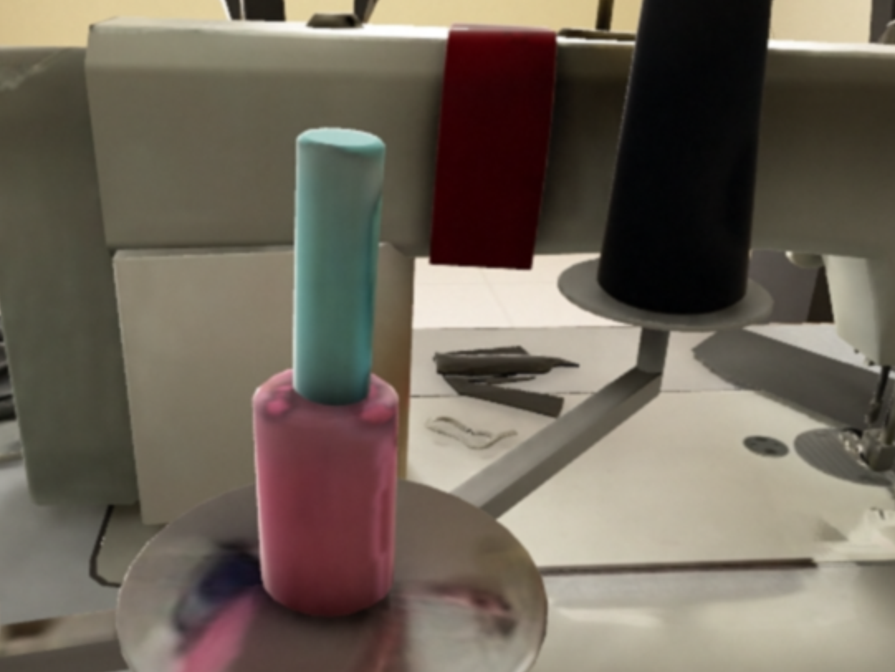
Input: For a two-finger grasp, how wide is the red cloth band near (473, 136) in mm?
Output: 48
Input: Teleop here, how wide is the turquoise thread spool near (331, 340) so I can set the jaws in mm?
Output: 19
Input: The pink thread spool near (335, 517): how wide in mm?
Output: 36
